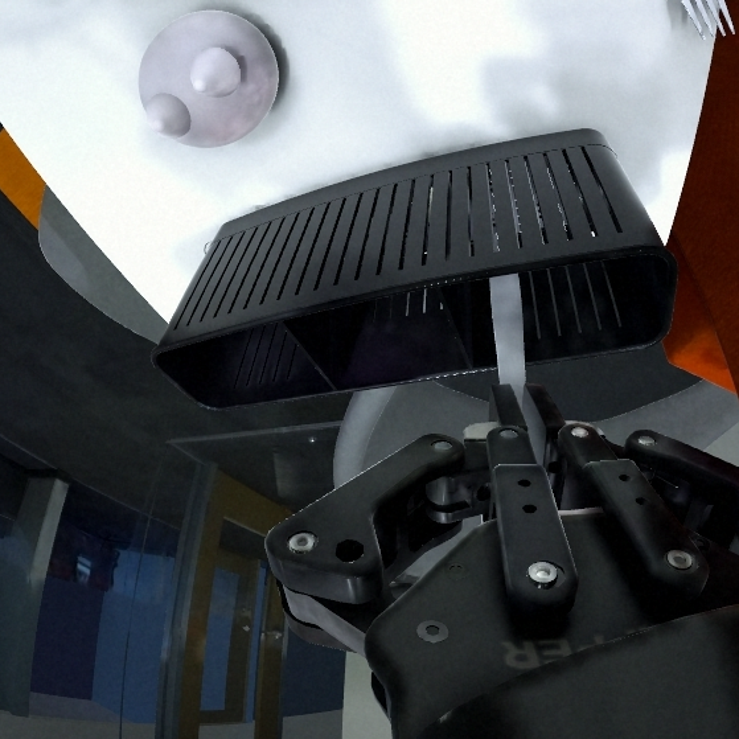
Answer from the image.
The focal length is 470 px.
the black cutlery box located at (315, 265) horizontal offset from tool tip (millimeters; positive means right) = -85
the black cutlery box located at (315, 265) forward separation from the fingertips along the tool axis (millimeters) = 61
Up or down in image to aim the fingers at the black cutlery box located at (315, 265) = up
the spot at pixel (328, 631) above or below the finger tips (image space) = below
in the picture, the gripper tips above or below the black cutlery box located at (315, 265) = below
